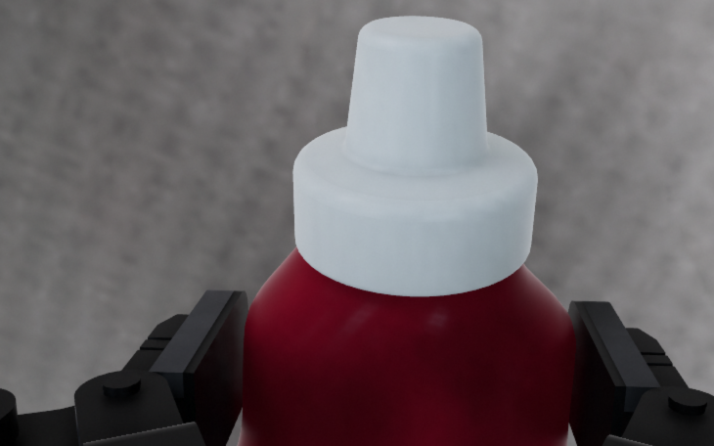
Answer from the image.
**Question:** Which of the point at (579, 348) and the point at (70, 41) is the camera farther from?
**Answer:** the point at (70, 41)

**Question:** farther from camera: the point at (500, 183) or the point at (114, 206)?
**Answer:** the point at (114, 206)

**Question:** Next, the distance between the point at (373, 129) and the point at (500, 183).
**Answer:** 0.020 m

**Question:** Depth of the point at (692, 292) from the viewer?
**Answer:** 0.201 m

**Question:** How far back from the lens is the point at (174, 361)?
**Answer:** 0.125 m

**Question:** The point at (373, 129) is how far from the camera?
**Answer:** 0.120 m

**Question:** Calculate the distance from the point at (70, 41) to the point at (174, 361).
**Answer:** 0.099 m

